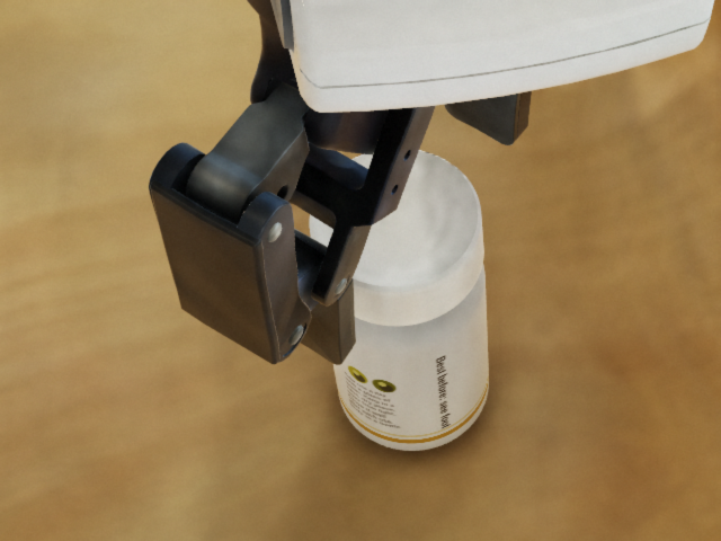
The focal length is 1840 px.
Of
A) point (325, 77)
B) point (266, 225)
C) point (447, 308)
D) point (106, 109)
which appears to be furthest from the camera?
point (106, 109)

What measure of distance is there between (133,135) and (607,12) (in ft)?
1.10

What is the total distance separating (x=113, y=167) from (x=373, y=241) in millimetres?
140

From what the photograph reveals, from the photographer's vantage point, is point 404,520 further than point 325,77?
Yes

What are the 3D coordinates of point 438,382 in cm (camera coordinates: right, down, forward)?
(2.1, 3.0, 50.0)

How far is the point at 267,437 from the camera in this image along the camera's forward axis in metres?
0.54

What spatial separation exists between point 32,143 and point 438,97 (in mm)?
328

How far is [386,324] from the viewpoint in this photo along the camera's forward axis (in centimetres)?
47.1

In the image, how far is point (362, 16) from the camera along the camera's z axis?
263 mm

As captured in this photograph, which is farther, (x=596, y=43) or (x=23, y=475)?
(x=23, y=475)

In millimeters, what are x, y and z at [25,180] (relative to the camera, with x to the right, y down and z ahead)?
(-105, -28, 573)

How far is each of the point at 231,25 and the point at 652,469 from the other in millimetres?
201

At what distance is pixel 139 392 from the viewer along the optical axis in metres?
0.54

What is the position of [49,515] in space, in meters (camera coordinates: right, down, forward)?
(-0.088, 0.069, 0.520)

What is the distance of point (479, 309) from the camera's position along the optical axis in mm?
489

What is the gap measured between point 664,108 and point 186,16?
0.16 meters

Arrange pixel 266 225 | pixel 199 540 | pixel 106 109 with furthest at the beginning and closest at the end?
pixel 106 109 > pixel 199 540 > pixel 266 225

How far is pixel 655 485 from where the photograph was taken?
1.714ft

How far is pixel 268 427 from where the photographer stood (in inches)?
21.21

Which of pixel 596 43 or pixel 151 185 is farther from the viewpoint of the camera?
pixel 151 185

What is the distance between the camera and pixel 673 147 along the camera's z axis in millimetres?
563

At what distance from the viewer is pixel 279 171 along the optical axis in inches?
14.42
